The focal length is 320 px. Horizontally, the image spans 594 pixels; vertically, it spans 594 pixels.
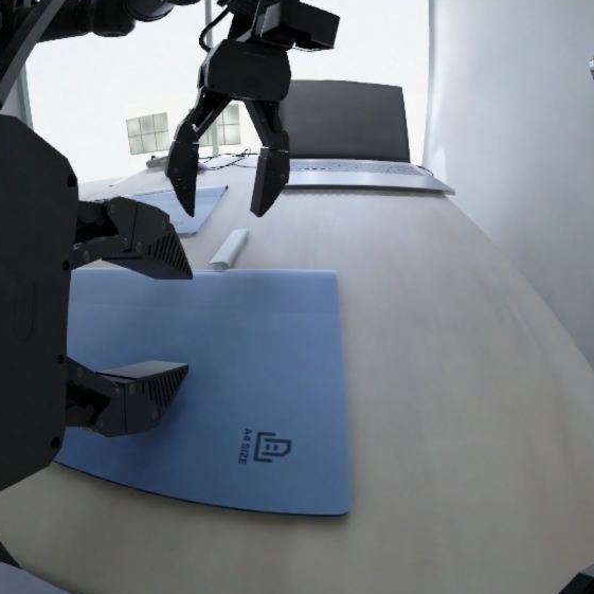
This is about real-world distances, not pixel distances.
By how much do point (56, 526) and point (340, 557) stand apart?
0.148 metres

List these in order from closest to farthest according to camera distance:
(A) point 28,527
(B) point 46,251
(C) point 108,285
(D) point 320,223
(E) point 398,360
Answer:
(B) point 46,251, (A) point 28,527, (E) point 398,360, (C) point 108,285, (D) point 320,223

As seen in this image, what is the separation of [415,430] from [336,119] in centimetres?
80.1

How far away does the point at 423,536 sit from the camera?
0.385 ft

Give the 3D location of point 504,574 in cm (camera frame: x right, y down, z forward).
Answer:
(10.4, 13.5, 9.1)

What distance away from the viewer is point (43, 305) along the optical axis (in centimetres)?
5.9

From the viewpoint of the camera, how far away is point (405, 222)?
1.454 ft

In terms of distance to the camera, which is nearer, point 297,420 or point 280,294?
point 297,420

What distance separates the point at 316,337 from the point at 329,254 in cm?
14.4

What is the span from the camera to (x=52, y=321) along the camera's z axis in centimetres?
6.2

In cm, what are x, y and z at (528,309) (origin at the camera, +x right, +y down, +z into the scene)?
(23.7, 1.3, 26.8)

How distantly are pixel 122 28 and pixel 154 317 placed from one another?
468 mm

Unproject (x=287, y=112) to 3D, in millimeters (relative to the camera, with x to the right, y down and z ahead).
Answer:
(-20, -483, 744)

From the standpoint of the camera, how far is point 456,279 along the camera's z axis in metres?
0.314

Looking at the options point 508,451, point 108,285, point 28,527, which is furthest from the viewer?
point 108,285

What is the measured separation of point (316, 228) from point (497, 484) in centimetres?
35.6

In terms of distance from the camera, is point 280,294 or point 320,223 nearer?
point 280,294

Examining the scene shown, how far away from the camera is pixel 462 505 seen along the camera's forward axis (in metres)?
0.128

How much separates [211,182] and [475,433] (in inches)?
25.74

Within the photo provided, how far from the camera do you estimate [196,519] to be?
0.126 metres

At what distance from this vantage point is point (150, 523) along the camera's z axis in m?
0.120

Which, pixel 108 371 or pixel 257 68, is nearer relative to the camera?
pixel 108 371

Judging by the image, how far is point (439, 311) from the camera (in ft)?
0.876
